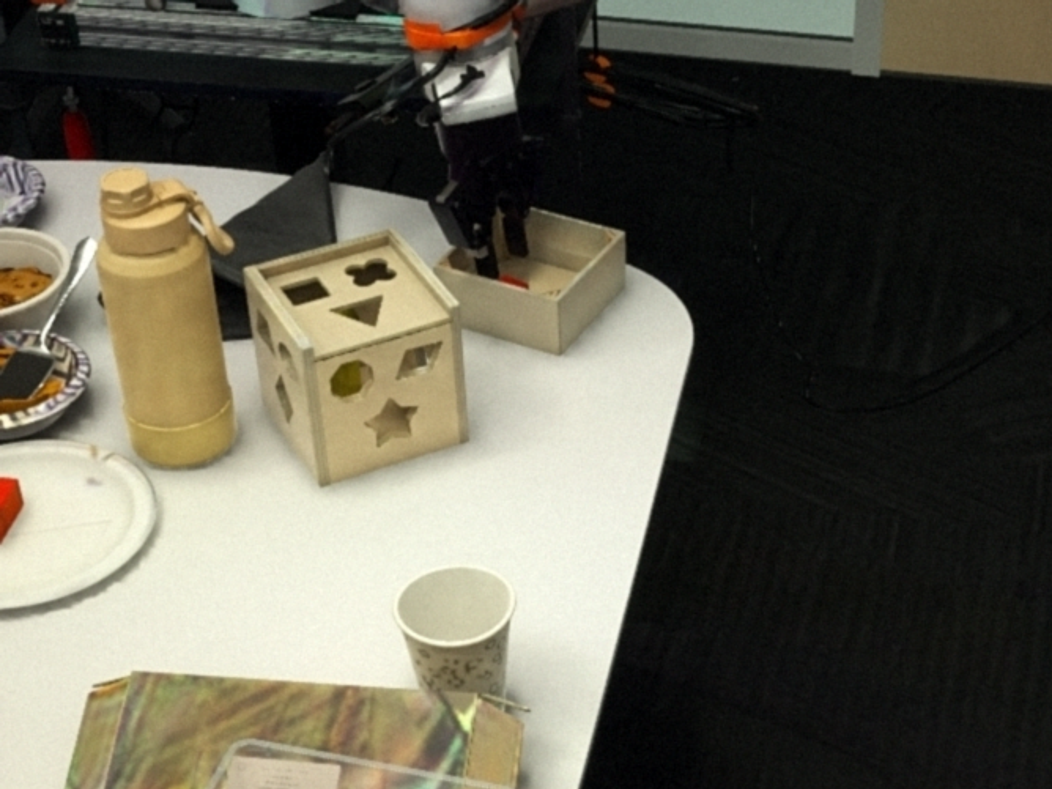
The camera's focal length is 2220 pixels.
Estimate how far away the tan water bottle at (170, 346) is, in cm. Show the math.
Physical size ≈ 8.9 cm
Edges: (115, 356), (221, 338)
Apparent size = √((221 - 115)² + (356 - 338)²) = 108 px
Distance = focal length · physical size / apparent size = 2220 · 8.9 / 108 = 182.9 cm
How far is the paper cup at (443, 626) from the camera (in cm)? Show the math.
Physical size ≈ 8.1 cm
Edges: (395, 621), (508, 634)
Apparent size = √((508 - 395)² + (634 - 621)²) = 114 px
Distance = focal length · physical size / apparent size = 2220 · 8.1 / 114 = 157.7 cm
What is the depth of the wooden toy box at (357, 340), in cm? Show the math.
Physical size ≈ 19.7 cm
Edges: (331, 244), (391, 466)
Apparent size = √((391 - 331)² + (466 - 244)²) = 230 px
Distance = focal length · physical size / apparent size = 2220 · 19.7 / 230 = 190.1 cm
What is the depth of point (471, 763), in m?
1.527
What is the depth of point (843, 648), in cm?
281.2
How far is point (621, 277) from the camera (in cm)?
208.3
